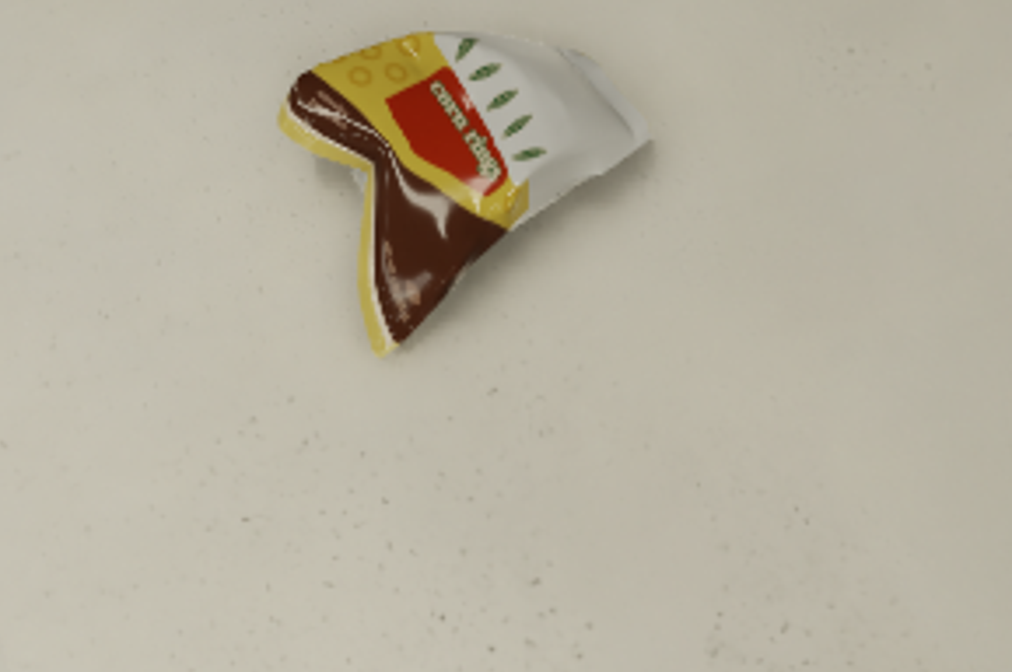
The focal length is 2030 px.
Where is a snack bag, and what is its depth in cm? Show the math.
Position in the image: (477, 134)
Opposite edges: (357, 50), (507, 232)
Span in the image = √((507 − 357)² + (232 − 50)²) = 236 px
True span ≈ 9.6 cm
Depth = focal length × true span ÷ span in the image = 2030 × 9.6 ÷ 236 = 82.6 cm
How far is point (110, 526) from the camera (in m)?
0.745
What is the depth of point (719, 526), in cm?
75.5
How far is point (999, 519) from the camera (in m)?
0.761
